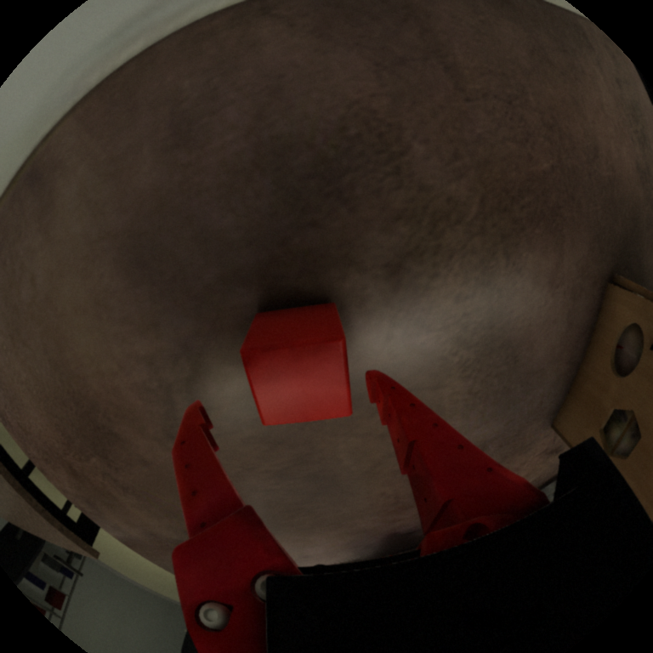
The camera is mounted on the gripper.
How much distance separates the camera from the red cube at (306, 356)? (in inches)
About 3.8 inches.
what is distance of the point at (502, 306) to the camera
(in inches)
About 5.4 inches.
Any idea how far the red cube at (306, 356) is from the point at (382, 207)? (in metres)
About 0.073 metres.
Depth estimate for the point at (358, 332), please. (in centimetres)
About 13.6 centimetres.
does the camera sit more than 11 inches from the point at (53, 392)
No.
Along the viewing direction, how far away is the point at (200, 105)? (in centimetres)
About 8.8 centimetres.
